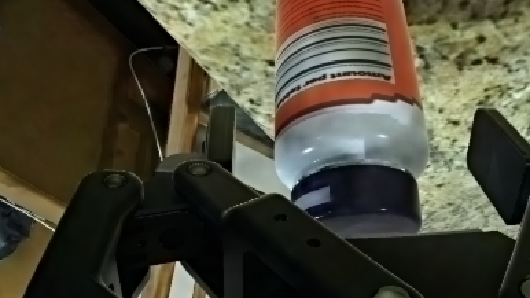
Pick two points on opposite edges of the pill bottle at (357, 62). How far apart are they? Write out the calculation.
Actual span ≈ 4.7 cm
Endpoints: (274, 70), (413, 58)
Span in the image = √((413 - 274)² + (70 - 58)²) = 140 px
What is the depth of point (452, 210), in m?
0.404
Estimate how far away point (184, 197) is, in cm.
11.1
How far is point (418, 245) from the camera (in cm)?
9.5
